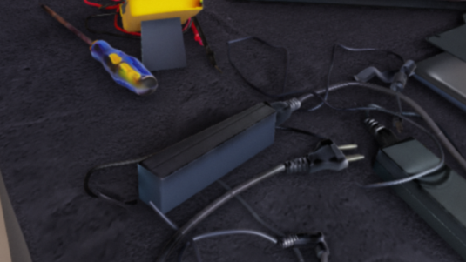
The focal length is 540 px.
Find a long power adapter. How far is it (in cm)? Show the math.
Location: (212, 156)
Edges: (206, 128), (232, 169)
Size in the image = sqrt((232 - 206)**2 + (169 - 128)**2) = 49 px
Real size ~ 4.3 cm
Distance = focal length * real size / size in the image = 540 * 4.3 / 49 = 47.4 cm
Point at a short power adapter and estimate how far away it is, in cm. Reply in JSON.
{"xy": [444, 207], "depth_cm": 42.0}
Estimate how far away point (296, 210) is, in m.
0.441
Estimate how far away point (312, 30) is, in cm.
68.4
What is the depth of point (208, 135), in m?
0.450
